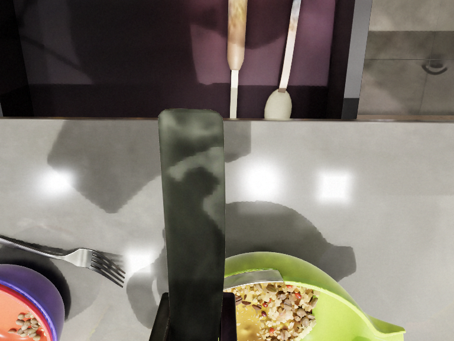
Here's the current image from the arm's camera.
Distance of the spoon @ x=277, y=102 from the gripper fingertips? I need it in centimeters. approximately 28.5 centimeters
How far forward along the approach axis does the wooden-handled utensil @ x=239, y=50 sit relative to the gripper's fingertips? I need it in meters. approximately 0.260 meters
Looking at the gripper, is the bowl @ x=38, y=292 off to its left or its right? left
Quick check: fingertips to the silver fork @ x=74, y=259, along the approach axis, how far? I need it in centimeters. approximately 12.9 centimeters
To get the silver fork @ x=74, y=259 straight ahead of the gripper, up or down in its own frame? down
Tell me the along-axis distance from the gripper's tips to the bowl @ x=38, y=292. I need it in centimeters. approximately 9.6 centimeters
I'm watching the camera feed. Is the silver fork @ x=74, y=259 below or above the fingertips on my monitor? above
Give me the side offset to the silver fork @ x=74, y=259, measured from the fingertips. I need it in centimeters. left 15.5 centimeters
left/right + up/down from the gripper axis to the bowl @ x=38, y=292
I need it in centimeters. left 17.7 centimeters, down 10.1 centimeters
